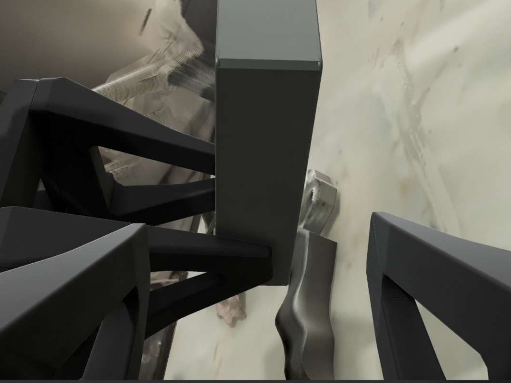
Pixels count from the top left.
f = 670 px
I need to move sideways to line up with the spot at 227,70, and the move is 0.7 cm left.
Compared with the fingertips, the spot at 308,152 sits off to the side by 1.3 cm right.
To center on the spot at 169,192, the arm must translate left.
Going by the hand-eye camera, the hand must shift toward the spot at 227,70 up.
Counting only the direction the gripper points, the spot at 227,70 is ahead of the jaw tips by 2.8 cm.
For the fingertips to be even with the spot at 308,152, the arm must advance 3.9 cm.
The depth of the spot at 169,192 is 24.4 cm.
